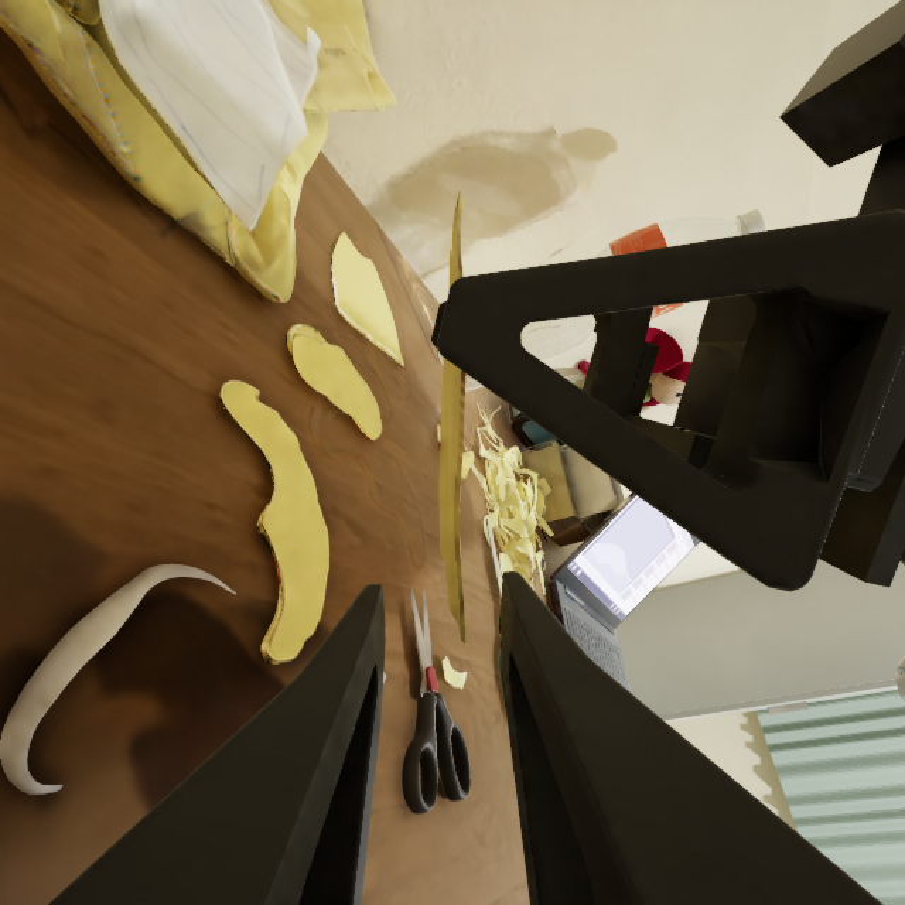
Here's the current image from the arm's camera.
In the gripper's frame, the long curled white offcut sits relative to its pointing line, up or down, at 5.6cm down.
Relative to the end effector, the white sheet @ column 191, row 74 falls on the left.
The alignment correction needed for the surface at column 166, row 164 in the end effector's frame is 12.8cm left and 6.4cm up.
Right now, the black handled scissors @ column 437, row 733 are 28.4cm from the gripper tips.
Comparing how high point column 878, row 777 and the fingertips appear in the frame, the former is lower.
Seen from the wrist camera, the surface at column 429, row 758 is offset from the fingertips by 0.9cm left.
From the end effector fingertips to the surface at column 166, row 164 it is 26.1cm.
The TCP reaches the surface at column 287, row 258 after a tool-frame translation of 8.8cm left, 1.3cm up and 25.9cm forward.
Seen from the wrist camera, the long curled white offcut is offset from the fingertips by 11.5cm left.
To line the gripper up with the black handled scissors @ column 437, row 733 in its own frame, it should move 0.5cm left and 25.0cm down.
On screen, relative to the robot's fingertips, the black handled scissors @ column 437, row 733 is lower.
